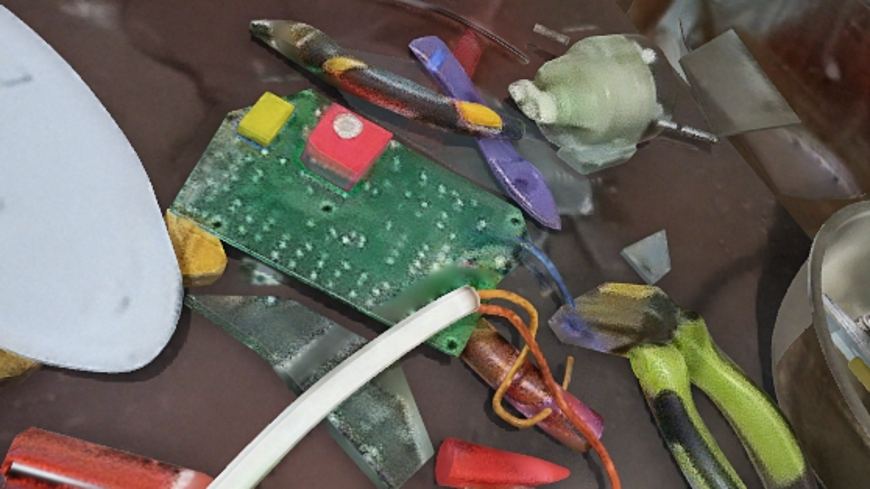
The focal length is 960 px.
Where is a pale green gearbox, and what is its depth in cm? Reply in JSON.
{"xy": [604, 120], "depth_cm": 42.5}
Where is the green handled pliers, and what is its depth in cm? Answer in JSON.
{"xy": [654, 343], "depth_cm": 38.2}
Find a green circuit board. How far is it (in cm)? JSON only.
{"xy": [351, 184], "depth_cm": 34.3}
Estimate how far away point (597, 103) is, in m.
0.419
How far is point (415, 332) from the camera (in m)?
0.277
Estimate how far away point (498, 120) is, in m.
0.402
